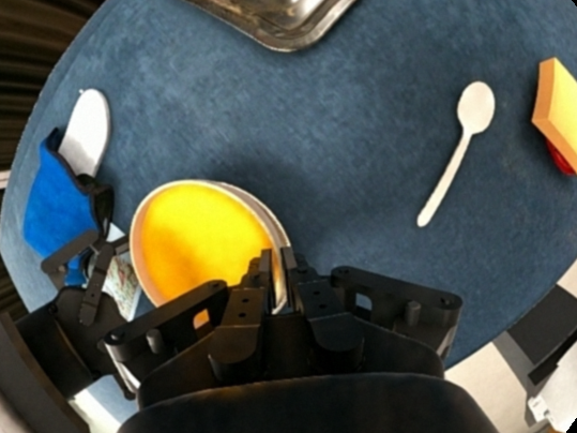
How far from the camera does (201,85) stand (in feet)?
0.625

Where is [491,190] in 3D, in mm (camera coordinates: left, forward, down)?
(-182, 176, -22)

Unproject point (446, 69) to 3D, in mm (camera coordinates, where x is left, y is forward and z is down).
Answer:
(-136, 160, -121)

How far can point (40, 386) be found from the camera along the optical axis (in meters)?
0.065

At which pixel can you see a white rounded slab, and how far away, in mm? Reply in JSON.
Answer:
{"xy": [81, 140], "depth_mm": 211}

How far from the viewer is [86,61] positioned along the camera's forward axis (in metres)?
0.197

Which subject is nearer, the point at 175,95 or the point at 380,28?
the point at 380,28

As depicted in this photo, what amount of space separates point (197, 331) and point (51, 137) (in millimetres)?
295

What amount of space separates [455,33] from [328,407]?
26.4cm

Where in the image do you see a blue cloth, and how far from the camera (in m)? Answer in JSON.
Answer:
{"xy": [72, 196], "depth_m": 0.193}

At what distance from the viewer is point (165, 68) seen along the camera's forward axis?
19.0 centimetres

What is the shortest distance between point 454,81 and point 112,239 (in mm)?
372

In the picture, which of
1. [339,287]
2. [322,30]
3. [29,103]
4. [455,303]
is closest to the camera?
[455,303]

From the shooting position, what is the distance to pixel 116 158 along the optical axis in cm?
21.7

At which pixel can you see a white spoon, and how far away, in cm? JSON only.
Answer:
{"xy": [474, 113], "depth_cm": 16.2}

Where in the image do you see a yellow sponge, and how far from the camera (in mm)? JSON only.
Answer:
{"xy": [540, 114], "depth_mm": 128}

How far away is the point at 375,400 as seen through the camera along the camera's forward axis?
21mm

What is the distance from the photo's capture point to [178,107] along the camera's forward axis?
0.648 feet

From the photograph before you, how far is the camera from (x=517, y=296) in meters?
0.191

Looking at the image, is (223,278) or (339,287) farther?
(223,278)

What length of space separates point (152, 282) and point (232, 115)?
0.152 meters
